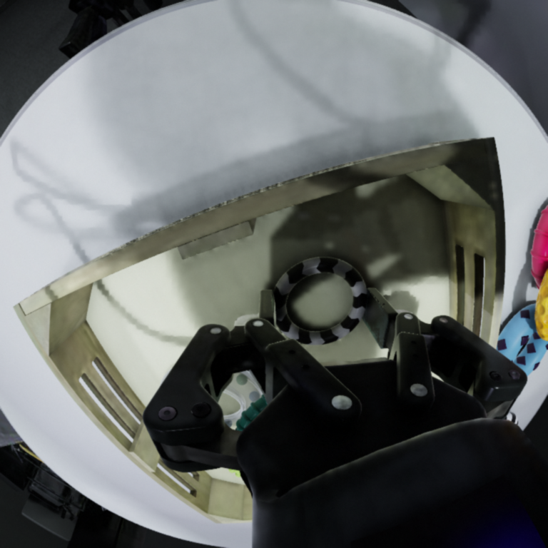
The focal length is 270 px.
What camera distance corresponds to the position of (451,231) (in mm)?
146

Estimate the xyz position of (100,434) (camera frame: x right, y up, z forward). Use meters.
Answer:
(-0.198, -0.184, 0.225)

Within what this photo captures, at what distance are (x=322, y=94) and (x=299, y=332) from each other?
144 mm

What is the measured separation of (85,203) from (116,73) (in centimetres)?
8.7

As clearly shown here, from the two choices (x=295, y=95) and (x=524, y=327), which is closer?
(x=295, y=95)

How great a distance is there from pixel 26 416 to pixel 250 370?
384 millimetres

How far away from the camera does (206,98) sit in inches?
5.00

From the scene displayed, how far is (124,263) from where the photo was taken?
4.08 inches

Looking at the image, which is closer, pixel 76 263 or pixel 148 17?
pixel 148 17

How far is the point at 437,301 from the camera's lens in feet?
0.562

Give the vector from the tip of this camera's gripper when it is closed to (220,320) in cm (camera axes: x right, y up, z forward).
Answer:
(-6.3, -1.3, 0.1)

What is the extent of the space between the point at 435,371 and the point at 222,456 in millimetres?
108

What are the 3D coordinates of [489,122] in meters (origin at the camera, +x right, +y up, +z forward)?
(0.156, 0.110, 0.129)

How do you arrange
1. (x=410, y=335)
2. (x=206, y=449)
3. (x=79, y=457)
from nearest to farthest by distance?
(x=206, y=449), (x=410, y=335), (x=79, y=457)

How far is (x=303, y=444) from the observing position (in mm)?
61

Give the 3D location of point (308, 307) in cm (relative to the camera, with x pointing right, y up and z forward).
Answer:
(2.2, -2.1, 16.8)

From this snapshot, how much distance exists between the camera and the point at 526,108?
12.1cm

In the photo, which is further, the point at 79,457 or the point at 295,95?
the point at 79,457

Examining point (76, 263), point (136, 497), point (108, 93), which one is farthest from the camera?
point (136, 497)

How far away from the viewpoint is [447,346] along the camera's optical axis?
117 mm

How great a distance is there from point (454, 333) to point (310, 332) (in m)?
0.089

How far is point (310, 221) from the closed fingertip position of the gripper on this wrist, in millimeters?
50

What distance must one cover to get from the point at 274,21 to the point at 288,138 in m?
0.079

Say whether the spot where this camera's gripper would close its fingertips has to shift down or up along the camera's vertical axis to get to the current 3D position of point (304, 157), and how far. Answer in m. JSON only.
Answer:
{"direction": "up", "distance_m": 0.082}

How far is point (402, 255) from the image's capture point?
158 mm

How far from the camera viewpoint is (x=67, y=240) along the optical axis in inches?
5.93

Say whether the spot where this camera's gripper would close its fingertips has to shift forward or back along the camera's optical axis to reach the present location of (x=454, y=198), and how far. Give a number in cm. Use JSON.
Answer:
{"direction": "back", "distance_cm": 4.4}
